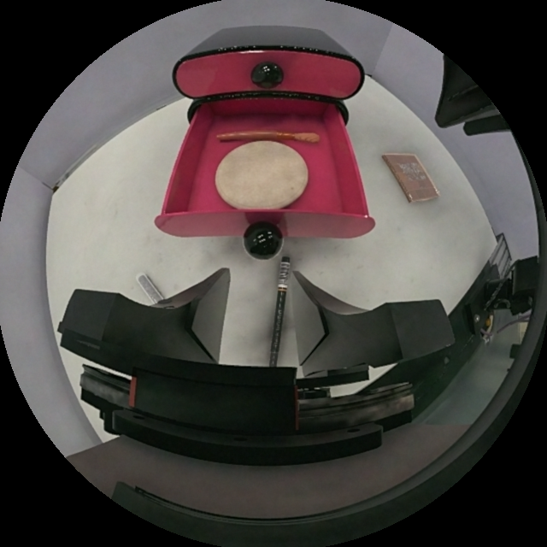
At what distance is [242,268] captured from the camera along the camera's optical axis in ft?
0.77

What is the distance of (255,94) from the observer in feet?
0.46

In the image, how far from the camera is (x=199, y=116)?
0.532 ft

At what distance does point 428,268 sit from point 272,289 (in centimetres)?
25.8

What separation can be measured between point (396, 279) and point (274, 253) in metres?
0.20

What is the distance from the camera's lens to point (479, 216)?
0.27 m

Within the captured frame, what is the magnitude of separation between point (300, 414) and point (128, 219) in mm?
346

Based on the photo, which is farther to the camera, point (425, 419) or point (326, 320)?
point (425, 419)

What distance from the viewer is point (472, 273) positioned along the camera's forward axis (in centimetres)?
24.6

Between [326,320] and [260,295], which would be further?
[260,295]

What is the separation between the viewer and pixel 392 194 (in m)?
0.26

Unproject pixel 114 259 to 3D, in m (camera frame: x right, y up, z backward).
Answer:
(-0.254, 0.023, -0.233)

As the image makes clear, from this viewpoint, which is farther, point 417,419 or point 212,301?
point 417,419

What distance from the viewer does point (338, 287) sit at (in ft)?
0.77

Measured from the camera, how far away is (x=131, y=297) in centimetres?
22.5

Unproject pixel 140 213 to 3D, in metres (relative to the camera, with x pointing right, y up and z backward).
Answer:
(-0.214, 0.097, -0.246)

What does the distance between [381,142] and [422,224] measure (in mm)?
189
